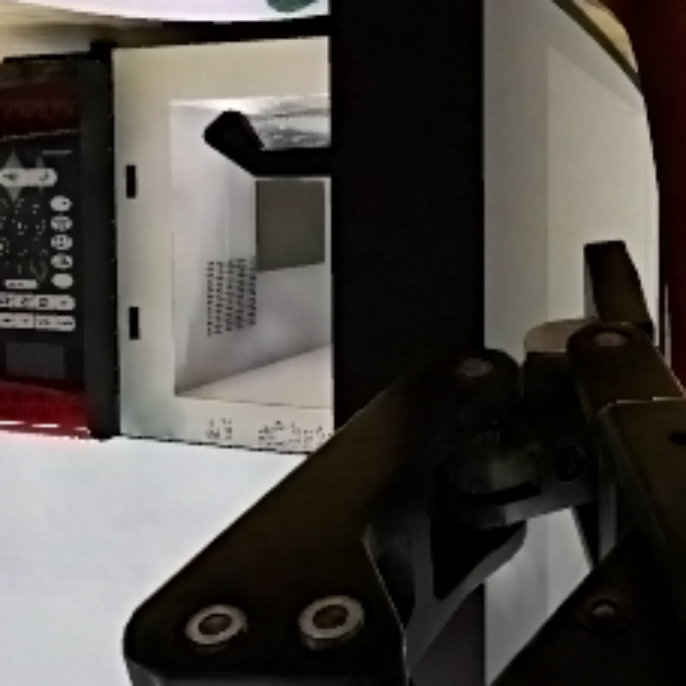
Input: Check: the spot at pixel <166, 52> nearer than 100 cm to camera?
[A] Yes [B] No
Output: A
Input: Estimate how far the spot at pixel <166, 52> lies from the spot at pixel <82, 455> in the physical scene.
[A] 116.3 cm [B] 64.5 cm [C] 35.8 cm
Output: B
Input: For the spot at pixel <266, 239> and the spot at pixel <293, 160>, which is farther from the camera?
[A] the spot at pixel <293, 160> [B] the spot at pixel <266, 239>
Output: B
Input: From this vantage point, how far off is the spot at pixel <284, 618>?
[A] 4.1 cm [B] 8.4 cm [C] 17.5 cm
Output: B
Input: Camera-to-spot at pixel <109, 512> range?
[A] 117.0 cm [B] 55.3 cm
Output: A
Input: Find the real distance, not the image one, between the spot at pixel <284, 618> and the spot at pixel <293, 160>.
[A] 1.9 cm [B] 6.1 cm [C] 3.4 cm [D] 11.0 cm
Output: D
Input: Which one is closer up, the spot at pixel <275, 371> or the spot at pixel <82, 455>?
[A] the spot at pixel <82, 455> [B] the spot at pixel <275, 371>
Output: B
